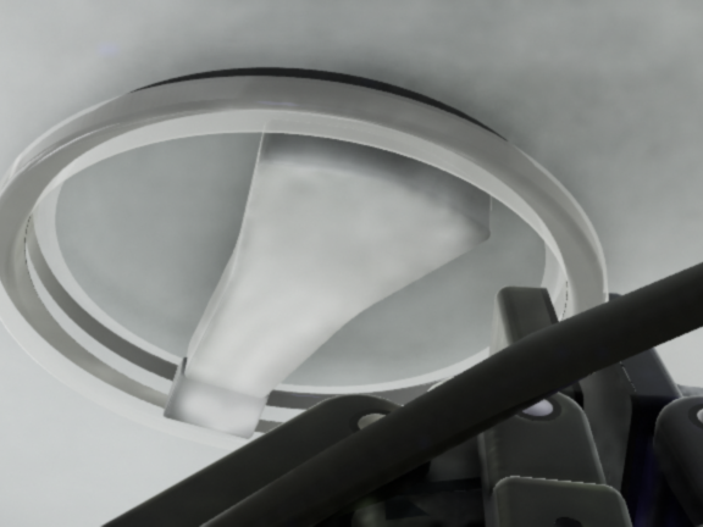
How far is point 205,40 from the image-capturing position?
5.97 inches

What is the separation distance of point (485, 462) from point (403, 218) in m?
0.04

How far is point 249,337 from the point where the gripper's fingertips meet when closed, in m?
0.05

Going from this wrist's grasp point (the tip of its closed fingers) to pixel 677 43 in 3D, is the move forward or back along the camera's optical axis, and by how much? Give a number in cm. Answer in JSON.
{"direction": "back", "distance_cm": 2.1}

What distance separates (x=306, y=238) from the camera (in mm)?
149

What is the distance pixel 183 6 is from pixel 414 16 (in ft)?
0.10

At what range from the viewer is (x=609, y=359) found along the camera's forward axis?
3.21 inches

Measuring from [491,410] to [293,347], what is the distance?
9.4 centimetres

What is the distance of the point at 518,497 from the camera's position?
99 millimetres

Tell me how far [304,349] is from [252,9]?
0.183 ft

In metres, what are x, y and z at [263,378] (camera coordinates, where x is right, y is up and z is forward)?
(-0.015, -0.019, 0.183)

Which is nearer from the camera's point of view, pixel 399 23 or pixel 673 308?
pixel 673 308

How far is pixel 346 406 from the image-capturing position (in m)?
0.12

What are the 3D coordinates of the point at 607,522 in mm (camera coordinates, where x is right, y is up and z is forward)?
(22, -23, 96)

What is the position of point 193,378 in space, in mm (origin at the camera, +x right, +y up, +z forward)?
(-27, -20, 185)

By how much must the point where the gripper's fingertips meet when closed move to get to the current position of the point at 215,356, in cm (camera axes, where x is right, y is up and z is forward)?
(-5.4, -0.3, 0.8)

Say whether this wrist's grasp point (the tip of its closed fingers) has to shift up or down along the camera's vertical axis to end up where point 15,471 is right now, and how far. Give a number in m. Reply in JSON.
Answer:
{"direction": "down", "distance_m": 0.037}

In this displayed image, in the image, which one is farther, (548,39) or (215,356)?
(215,356)

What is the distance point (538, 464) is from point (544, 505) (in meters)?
0.01

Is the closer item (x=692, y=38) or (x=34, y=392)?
(x=692, y=38)

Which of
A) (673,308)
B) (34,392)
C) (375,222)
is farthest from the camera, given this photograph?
(34,392)

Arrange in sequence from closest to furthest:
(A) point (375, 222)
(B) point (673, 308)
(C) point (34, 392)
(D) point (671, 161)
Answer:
(B) point (673, 308) < (A) point (375, 222) < (D) point (671, 161) < (C) point (34, 392)

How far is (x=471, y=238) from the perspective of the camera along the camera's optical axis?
146mm

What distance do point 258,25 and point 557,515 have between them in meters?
0.08

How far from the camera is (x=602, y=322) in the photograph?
82 millimetres

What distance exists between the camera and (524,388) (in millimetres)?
82

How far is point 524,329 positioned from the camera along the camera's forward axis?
0.491 feet
